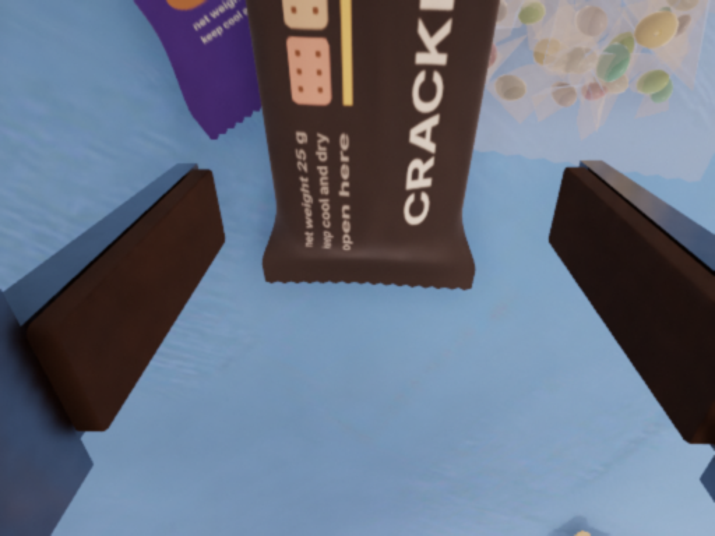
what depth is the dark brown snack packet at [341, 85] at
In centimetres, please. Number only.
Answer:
7.6
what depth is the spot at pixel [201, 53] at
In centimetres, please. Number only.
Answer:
8.8
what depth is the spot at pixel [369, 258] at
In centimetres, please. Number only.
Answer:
11.3
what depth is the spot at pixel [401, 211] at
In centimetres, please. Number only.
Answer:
9.1
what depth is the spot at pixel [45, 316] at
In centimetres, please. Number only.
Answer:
4.4
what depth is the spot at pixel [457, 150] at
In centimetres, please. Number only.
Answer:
8.5
